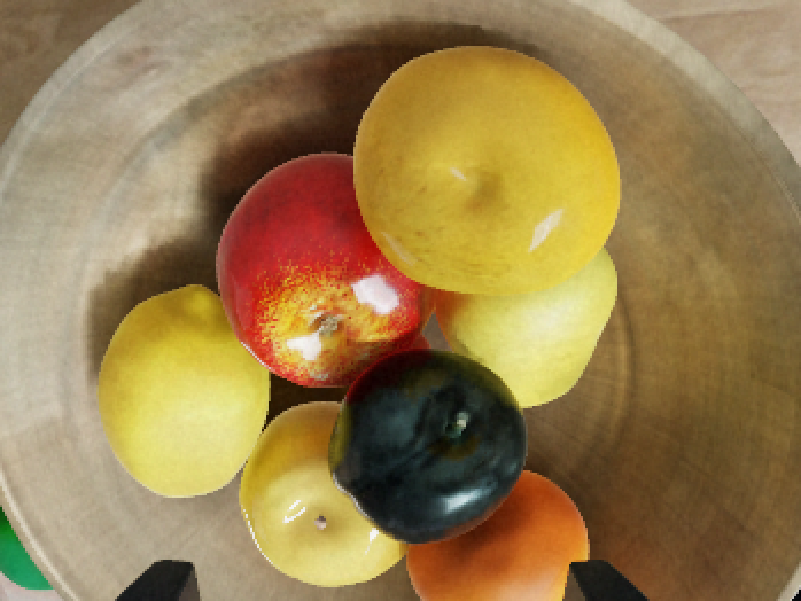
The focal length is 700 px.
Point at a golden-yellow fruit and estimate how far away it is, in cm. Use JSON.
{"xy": [487, 177], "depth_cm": 17.6}
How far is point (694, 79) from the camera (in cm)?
16.1
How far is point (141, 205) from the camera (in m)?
0.26
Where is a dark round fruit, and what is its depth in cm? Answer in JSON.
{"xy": [446, 436], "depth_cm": 21.3}
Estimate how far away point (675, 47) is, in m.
0.16
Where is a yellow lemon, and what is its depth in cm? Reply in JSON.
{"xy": [200, 430], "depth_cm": 24.1}
